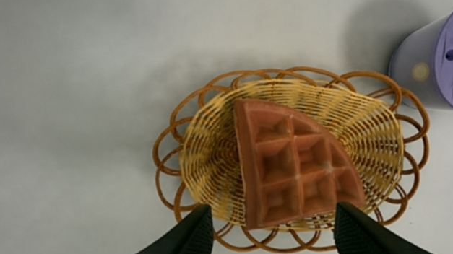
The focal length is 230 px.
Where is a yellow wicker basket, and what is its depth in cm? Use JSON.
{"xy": [225, 124], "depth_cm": 17.5}
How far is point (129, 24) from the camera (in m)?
0.17
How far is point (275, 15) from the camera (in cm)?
17.7
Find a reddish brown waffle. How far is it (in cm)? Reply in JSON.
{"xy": [285, 190], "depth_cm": 14.7}
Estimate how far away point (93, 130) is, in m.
0.18
